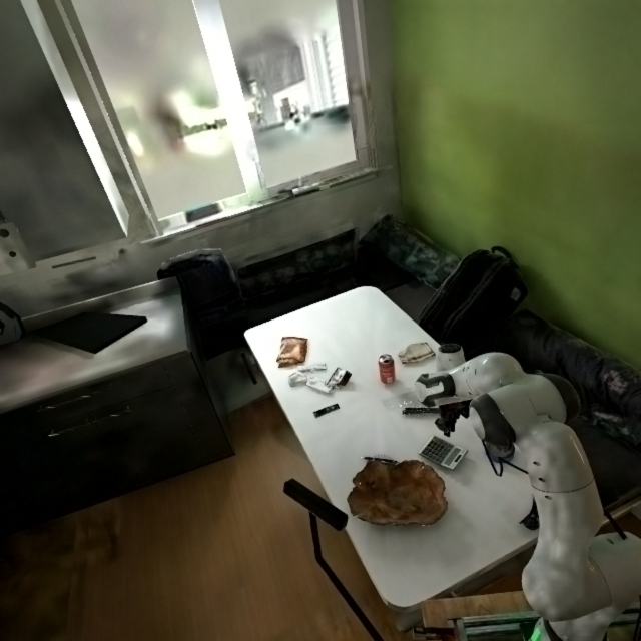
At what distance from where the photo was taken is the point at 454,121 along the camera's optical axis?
7.885 feet

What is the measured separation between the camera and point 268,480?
2.528 meters

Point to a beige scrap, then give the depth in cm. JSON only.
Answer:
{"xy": [412, 352], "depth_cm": 206.1}

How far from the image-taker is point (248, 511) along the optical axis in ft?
7.856

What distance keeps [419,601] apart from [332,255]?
2.143m

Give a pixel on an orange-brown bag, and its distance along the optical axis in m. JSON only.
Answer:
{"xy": [290, 355], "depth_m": 2.172}

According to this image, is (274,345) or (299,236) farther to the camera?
(299,236)

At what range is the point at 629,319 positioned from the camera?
5.927 ft

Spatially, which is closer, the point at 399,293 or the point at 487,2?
the point at 487,2

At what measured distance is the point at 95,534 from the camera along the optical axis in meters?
2.432

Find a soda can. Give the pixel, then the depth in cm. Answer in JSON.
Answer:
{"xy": [388, 378], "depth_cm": 191.3}

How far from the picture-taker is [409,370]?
1.988 metres

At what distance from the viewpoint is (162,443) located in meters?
2.405

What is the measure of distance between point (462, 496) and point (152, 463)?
1677mm

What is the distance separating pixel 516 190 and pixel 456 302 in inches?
23.09

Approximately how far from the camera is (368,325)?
2292 mm

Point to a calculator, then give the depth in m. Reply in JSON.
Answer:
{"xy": [434, 453], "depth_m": 1.615}

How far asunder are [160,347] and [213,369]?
25.17 inches

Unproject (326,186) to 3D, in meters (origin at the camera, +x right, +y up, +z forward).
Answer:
(0.035, 0.842, 2.901)

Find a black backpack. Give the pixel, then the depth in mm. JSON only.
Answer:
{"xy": [463, 303], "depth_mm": 2210}

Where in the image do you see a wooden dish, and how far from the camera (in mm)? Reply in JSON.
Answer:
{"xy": [399, 492], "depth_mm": 1520}

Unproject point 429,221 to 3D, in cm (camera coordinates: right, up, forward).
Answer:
(70.4, 63.9, 298.4)

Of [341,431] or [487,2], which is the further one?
[487,2]
